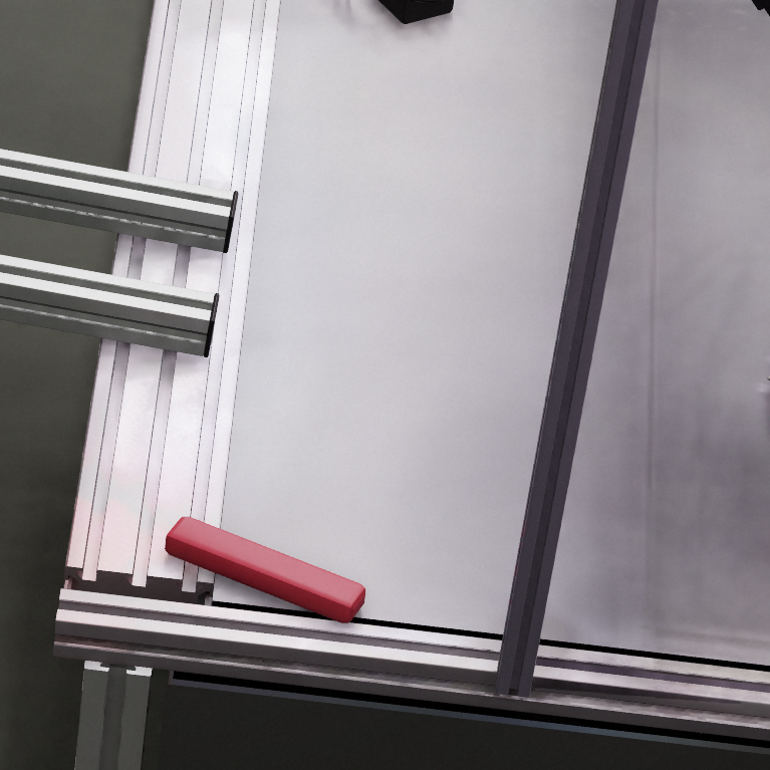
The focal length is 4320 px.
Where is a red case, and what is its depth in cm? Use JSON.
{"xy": [278, 574], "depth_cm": 256.6}
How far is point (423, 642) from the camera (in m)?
2.559
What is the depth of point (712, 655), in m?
2.574
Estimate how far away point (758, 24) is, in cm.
311.5
